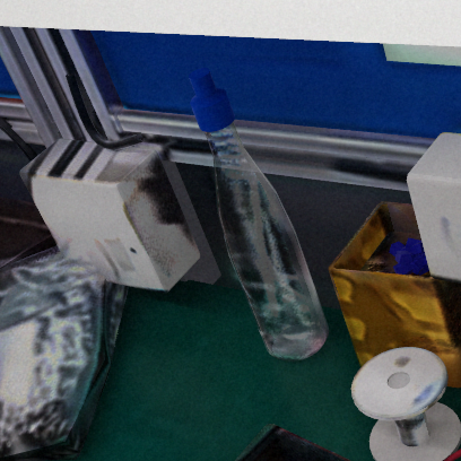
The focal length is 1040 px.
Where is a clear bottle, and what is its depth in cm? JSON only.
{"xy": [249, 223], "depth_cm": 77.1}
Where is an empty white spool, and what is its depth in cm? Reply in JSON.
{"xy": [414, 398], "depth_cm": 70.9}
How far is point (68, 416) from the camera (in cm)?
83.7
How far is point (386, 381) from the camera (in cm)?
72.7
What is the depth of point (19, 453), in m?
0.83
